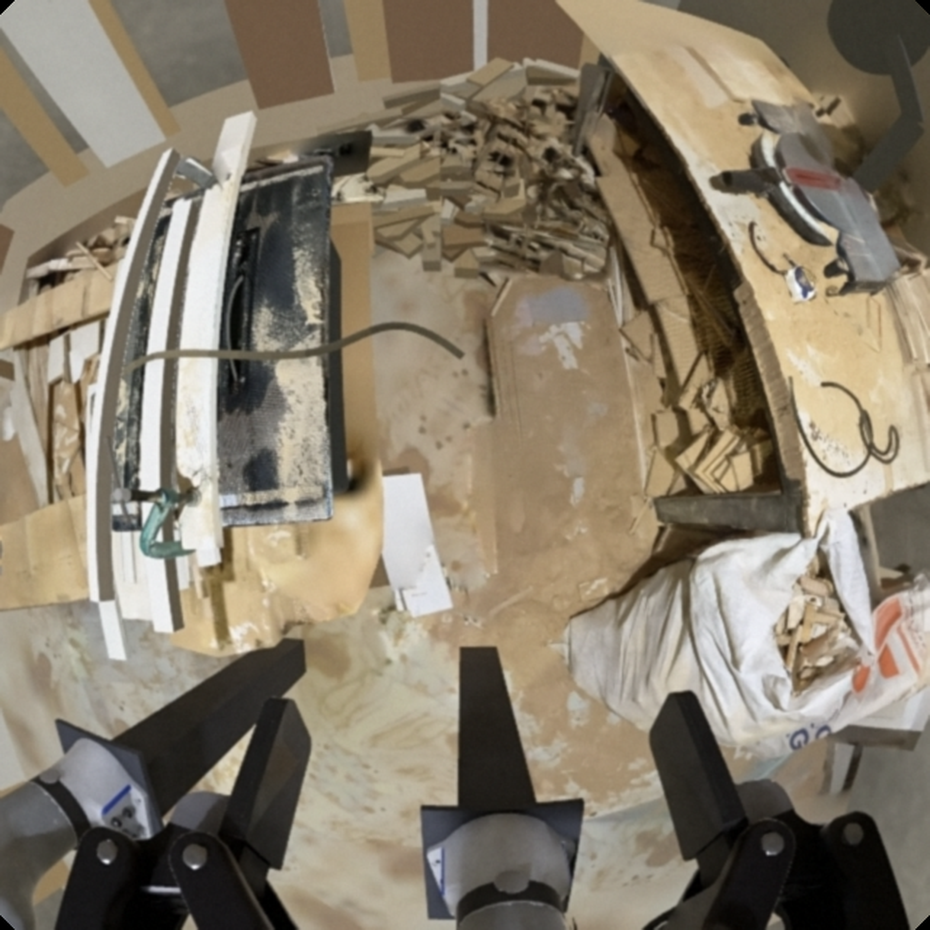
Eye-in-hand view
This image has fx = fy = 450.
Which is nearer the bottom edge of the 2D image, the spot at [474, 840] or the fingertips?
the spot at [474, 840]
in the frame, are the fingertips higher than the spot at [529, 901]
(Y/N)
Y
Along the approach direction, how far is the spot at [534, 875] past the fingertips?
5.5 centimeters
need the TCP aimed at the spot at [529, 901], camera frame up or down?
down
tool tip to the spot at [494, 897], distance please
41.1 centimeters
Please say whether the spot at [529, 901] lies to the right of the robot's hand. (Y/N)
Y
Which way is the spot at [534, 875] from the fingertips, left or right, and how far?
6.8 centimeters right
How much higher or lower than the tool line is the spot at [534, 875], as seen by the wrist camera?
42.7 centimeters down
